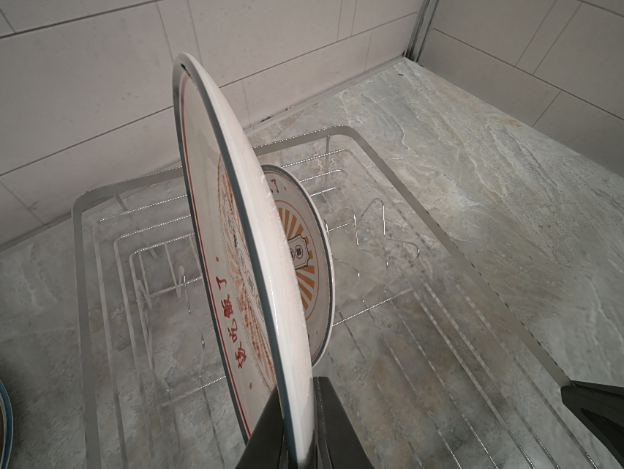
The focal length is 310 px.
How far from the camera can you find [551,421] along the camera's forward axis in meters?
0.316

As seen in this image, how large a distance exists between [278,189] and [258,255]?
21.5cm

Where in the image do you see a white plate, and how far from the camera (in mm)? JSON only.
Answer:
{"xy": [239, 197], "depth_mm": 60}

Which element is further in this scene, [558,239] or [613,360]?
[558,239]

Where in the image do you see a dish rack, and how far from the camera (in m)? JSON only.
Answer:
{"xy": [552, 371], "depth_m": 0.237}

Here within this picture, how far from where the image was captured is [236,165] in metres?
0.061

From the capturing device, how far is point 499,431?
0.307 meters

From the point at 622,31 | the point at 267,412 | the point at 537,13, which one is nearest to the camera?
the point at 267,412

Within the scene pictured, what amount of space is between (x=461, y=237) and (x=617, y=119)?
0.406 meters

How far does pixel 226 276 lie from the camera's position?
0.202 m

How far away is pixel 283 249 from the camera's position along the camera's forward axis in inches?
2.73

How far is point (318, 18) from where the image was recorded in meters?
0.506

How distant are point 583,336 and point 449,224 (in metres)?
0.197

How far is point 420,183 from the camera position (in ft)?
1.594

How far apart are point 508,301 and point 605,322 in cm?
11.5

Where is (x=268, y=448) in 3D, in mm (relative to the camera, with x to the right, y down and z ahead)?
(-9, 44, 64)

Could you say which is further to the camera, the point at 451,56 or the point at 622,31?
the point at 451,56

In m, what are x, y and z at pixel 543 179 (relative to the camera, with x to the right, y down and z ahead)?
(0.377, -0.090, 0.512)

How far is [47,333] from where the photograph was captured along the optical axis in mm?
325
